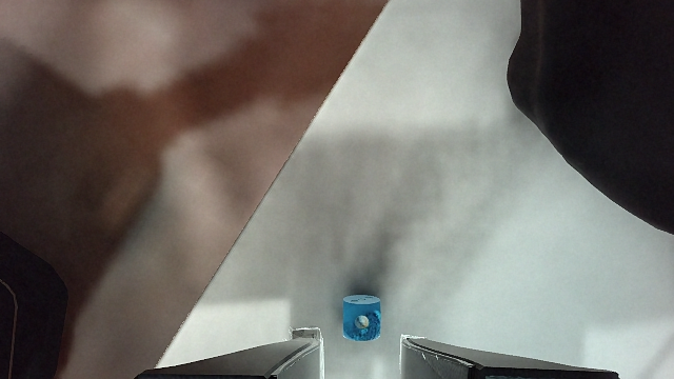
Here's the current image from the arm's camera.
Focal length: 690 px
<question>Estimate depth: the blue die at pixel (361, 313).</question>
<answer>0.227 meters.</answer>
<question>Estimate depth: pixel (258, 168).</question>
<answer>0.983 meters.</answer>
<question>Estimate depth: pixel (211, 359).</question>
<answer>0.149 meters.</answer>
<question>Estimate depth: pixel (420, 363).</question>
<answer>0.173 meters.</answer>
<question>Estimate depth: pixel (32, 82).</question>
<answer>0.977 meters.</answer>
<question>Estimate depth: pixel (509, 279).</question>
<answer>0.238 meters.</answer>
